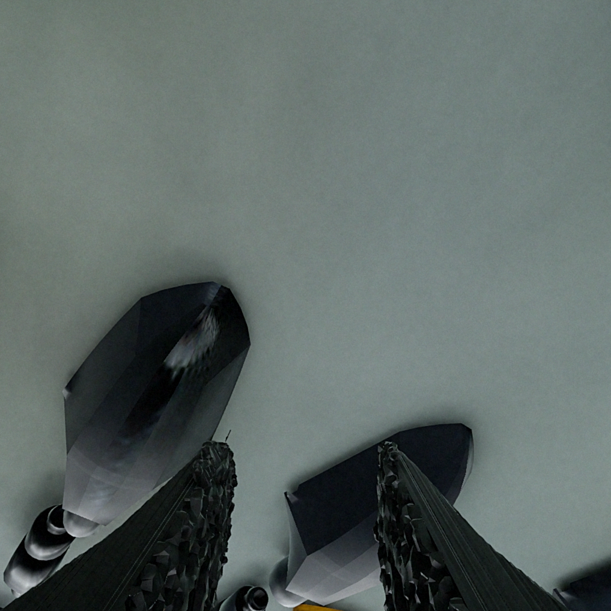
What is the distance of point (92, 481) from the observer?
13.2cm

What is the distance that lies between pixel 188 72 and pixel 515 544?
174mm

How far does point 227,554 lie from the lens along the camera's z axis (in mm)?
189

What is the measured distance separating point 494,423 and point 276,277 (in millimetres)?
74

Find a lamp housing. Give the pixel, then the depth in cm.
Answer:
(165, 343), 11.0 cm

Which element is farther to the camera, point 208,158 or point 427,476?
point 427,476

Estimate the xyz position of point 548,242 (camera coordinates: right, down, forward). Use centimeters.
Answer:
(5.2, -1.3, 10.1)

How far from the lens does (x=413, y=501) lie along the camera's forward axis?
2.82 inches

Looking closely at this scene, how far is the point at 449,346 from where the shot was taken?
12.0 centimetres

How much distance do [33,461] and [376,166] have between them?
15.6 centimetres

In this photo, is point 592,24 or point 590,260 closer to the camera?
point 592,24

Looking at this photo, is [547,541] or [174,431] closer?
[174,431]

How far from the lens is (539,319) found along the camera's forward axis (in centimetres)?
11.2

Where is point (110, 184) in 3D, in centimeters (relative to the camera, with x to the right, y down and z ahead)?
(-4.3, -2.7, 10.4)

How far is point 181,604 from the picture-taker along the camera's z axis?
6.3 cm

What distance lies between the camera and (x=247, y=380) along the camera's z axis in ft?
0.439

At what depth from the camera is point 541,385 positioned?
0.123 metres

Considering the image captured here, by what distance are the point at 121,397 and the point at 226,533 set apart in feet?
0.142
